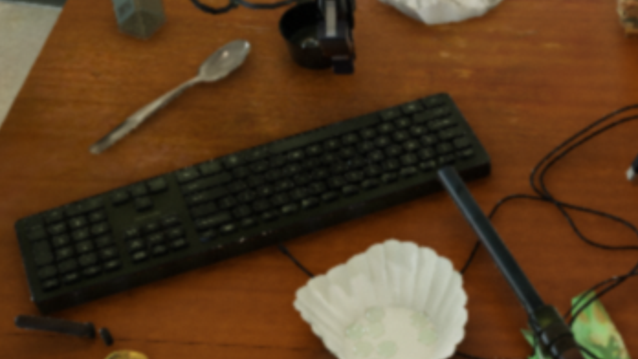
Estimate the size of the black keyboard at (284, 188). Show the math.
Physical size: about 44.8 cm
Edges: (25, 269), (472, 131)
Size in pixels = sqrt((472 - 25)^2 + (269 - 131)^2) = 468 px
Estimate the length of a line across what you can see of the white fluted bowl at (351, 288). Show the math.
Physical size: about 13.3 cm
Edges: (327, 347), (460, 275)
Size in pixels = sqrt((460 - 327)^2 + (347 - 275)^2) = 151 px
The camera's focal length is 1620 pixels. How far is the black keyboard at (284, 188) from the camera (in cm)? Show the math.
Depth = focal length * physical size / size in pixels = 1620 * 44.8 / 468 = 155.1 cm
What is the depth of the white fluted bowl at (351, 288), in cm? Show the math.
Depth = focal length * physical size / size in pixels = 1620 * 13.3 / 151 = 142.7 cm
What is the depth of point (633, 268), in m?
1.523
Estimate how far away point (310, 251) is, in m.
1.551
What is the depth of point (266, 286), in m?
1.517
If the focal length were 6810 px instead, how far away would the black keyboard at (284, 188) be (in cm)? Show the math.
Depth = focal length * physical size / size in pixels = 6810 * 44.8 / 468 = 651.9 cm
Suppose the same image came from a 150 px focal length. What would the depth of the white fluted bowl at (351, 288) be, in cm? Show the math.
Depth = focal length * physical size / size in pixels = 150 * 13.3 / 151 = 13.2 cm
